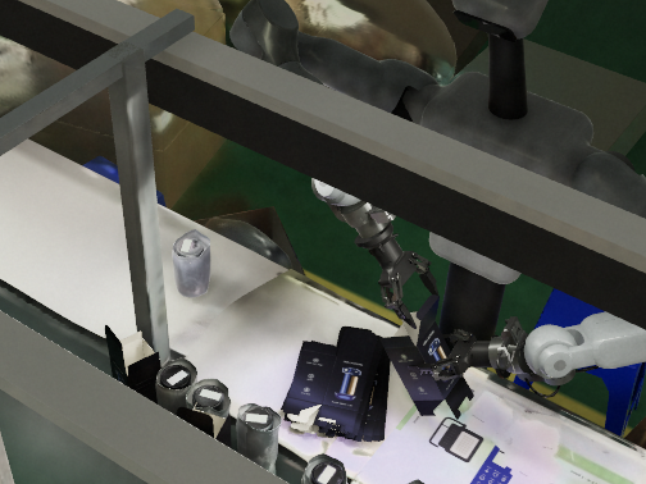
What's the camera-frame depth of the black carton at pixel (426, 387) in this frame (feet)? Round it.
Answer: 7 feet
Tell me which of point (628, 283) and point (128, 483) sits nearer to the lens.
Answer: point (628, 283)
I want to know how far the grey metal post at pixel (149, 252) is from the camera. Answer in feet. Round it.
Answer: 7 feet
